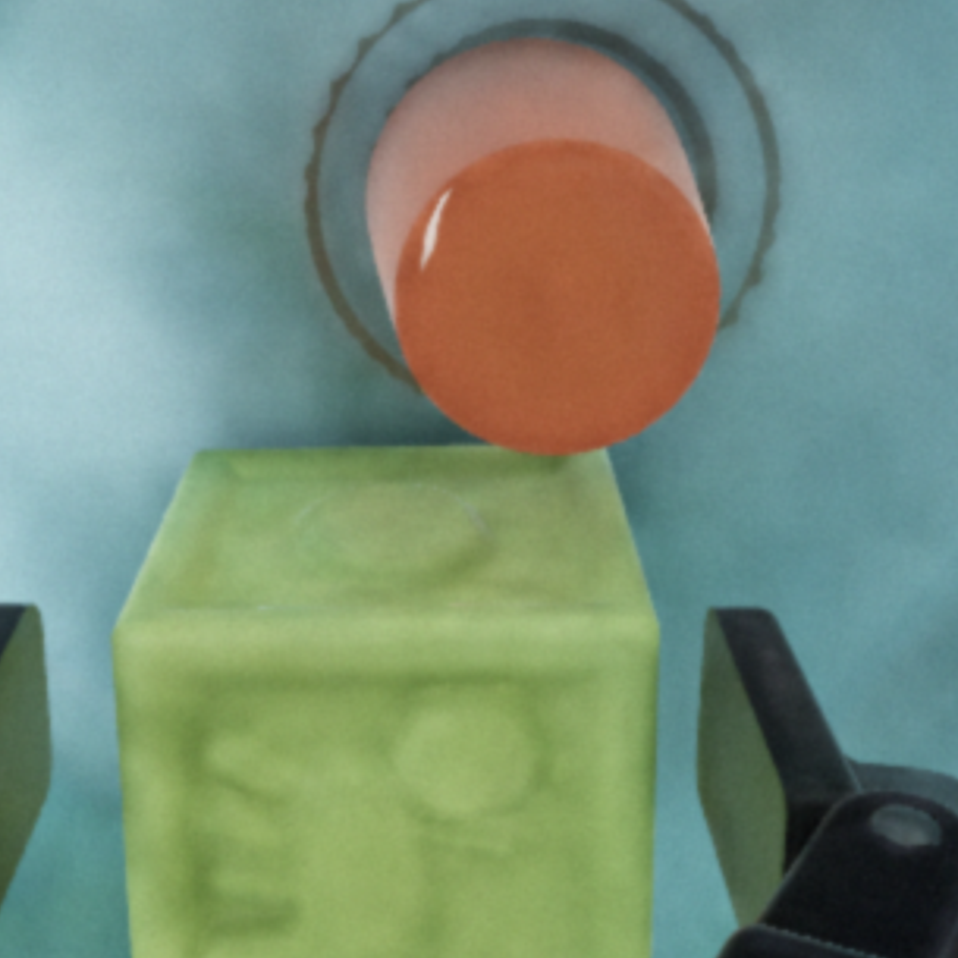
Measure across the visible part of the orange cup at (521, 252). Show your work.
Actual size ≈ 3.0 cm
Endpoints: (386, 298), (696, 194)
Size in the image = √((696 − 386)² + (298 − 194)²) = 327 px
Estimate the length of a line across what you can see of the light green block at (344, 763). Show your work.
Actual size ≈ 5.4 cm
Endpoints: (120, 763), (655, 763)
Size in the image = 655 − 120 = 535 px
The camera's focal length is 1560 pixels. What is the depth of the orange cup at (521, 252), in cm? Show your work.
Depth = focal length × actual size ÷ size in the image = 1560 × 3.0 ÷ 327 = 14.3 cm
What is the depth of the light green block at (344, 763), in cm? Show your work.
Depth = focal length × actual size ÷ size in the image = 1560 × 5.4 ÷ 535 = 15.7 cm
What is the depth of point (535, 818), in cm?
15.9
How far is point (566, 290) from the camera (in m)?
0.15
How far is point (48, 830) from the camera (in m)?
0.20
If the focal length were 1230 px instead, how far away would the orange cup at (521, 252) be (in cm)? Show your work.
Depth = focal length × actual size ÷ size in the image = 1230 × 3.0 ÷ 327 = 11.3 cm
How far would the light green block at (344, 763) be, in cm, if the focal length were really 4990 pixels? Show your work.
Depth = focal length × actual size ÷ size in the image = 4990 × 5.4 ÷ 535 = 50.4 cm
